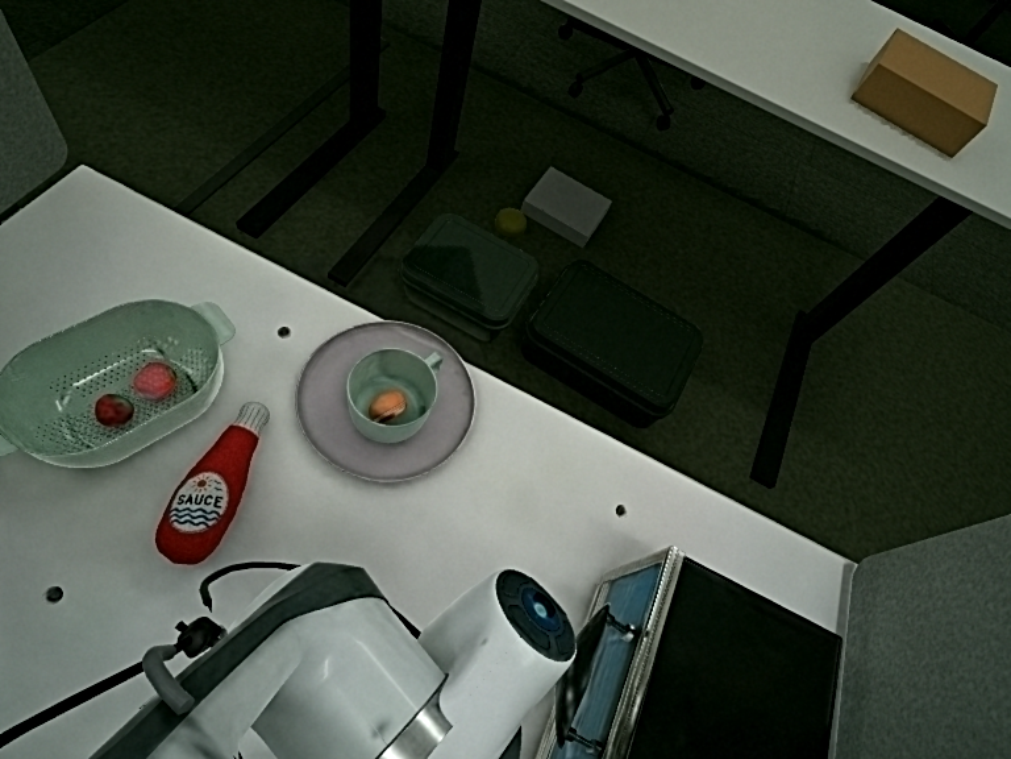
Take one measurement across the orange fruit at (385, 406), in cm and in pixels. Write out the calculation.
Real size ≈ 5.7 cm
Opposite edges: (370, 417), (403, 395)
Apparent size = √((403 − 370)² + (417 − 395)²) = 40 px
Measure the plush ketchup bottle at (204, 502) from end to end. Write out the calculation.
Real size ≈ 22.7 cm
Opposite edges: (174, 563), (255, 401)
Apparent size = √((255 − 174)² + (563 − 401)²) = 181 px
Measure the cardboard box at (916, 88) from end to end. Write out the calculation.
Real size ≈ 28.0 cm
Opposite edges: (870, 62), (985, 127)
Apparent size = √((985 − 870)² + (127 − 62)²) = 132 px
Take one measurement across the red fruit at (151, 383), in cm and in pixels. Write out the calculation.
Real size ≈ 5.5 cm
Opposite edges: (139, 396), (169, 366)
Apparent size = √((169 − 139)² + (396 − 366)²) = 42 px
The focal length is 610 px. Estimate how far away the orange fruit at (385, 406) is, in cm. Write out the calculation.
Distance from the camera = focal length × real size / apparent size = 610 × 5.7 / 40 = 86.9 cm
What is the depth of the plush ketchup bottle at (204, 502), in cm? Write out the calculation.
Distance from the camera = focal length × real size / apparent size = 610 × 22.7 / 181 = 76.5 cm
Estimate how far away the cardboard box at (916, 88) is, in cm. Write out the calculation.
Distance from the camera = focal length × real size / apparent size = 610 × 28.0 / 132 = 129.4 cm
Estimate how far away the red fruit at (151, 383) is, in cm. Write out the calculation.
Distance from the camera = focal length × real size / apparent size = 610 × 5.5 / 42 = 79.9 cm
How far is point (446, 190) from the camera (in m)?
1.991
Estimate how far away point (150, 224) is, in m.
1.012
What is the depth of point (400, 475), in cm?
89.7
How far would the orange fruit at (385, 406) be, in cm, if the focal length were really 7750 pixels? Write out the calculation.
Distance from the camera = focal length × real size / apparent size = 7750 × 5.7 / 40 = 1104.4 cm
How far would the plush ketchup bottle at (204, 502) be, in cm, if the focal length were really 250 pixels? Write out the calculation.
Distance from the camera = focal length × real size / apparent size = 250 × 22.7 / 181 = 31.4 cm
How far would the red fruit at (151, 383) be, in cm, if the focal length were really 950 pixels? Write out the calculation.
Distance from the camera = focal length × real size / apparent size = 950 × 5.5 / 42 = 124.4 cm
